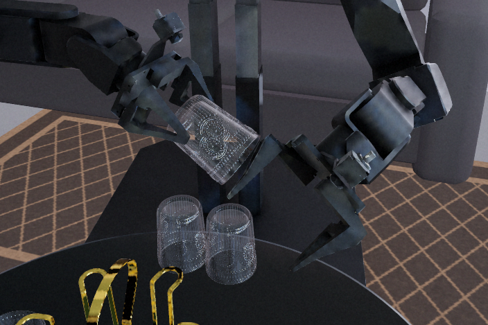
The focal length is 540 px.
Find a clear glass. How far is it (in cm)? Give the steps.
Location: (237, 226)
Opposite edges: (231, 203), (231, 284)
Span in pixels = 284 − 203 = 81 px
Physical span ≈ 11.8 cm
Depth = focal length × physical span ÷ span in pixels = 540 × 11.8 ÷ 81 = 78.7 cm
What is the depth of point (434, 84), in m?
0.771
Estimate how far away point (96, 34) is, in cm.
67.2
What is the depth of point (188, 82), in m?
0.713
